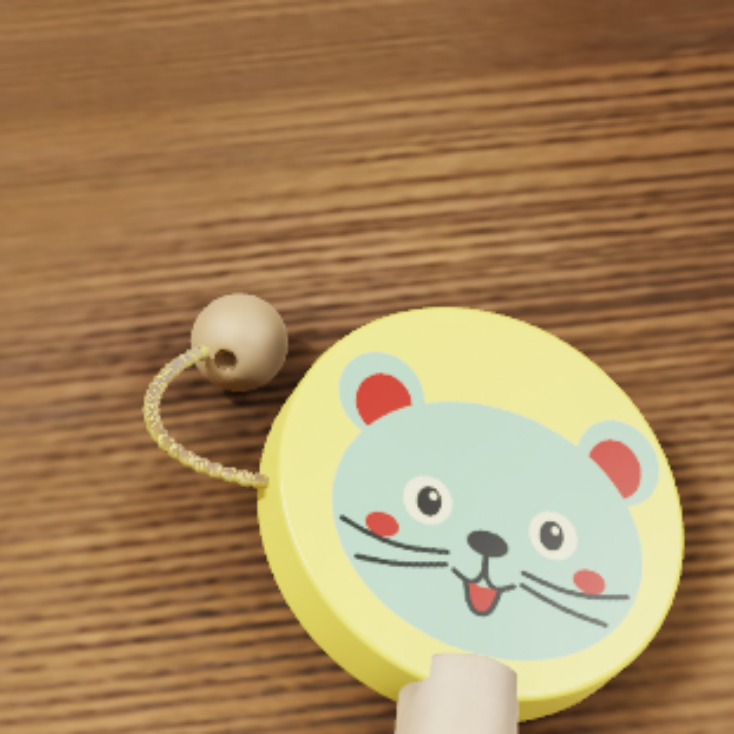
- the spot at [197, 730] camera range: 29cm
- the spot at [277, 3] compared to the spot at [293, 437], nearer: the spot at [293, 437]
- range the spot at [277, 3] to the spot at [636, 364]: 7cm
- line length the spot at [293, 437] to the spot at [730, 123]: 9cm
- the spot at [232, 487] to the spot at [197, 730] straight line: 3cm
